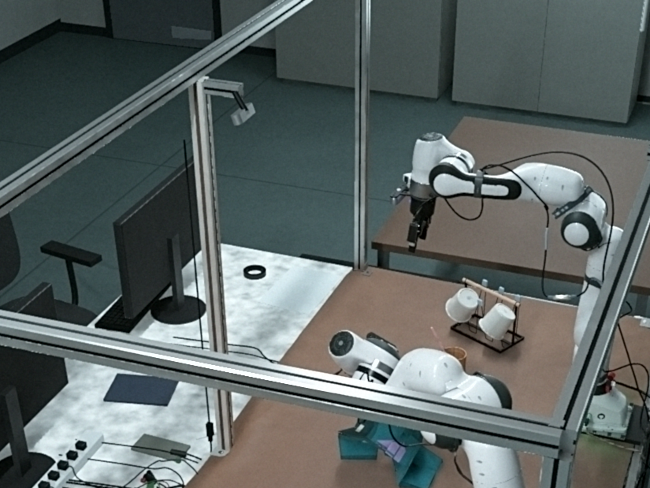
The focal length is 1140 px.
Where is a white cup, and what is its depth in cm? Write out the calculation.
Location: (504, 316)
Endpoints: (486, 334), (510, 309)
Span in the image = sqrt((510 - 486)**2 + (334 - 309)**2) = 35 px
Physical span ~ 11.9 cm
Distance = focal length * physical span / span in the image = 1140 * 11.9 / 35 = 387.6 cm
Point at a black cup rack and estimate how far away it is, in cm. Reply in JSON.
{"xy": [462, 333], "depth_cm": 396.9}
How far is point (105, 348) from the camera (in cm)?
171.6
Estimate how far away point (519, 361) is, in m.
3.843
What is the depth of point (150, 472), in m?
3.315
